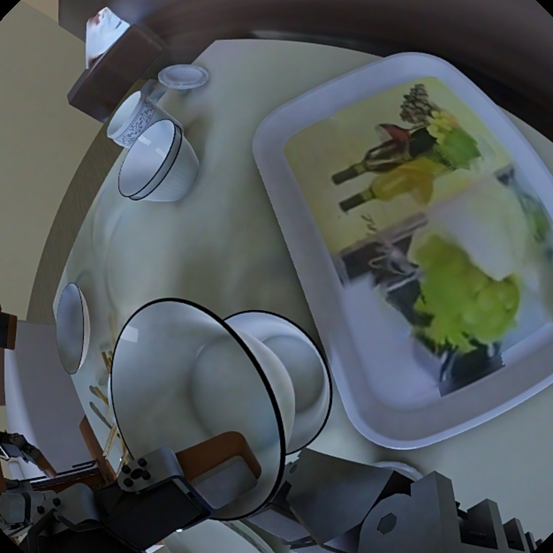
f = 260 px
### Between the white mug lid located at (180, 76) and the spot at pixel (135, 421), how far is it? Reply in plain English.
Around 521 millimeters, point to point.

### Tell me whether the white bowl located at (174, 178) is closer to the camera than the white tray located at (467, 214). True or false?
False

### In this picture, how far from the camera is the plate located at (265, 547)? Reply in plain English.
That's 171 millimeters.

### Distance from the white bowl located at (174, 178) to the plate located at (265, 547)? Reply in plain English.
436 millimeters

